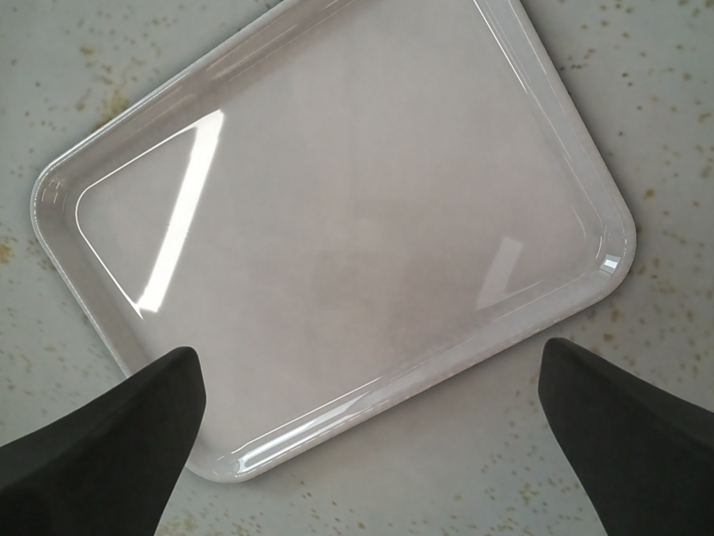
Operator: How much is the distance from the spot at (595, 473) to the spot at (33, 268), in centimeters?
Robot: 28.0 centimetres
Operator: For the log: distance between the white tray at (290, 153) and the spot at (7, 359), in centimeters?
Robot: 20.5 centimetres
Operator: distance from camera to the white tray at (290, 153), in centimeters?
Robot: 21.7 centimetres
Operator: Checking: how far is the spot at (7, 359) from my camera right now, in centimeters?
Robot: 25.1 centimetres
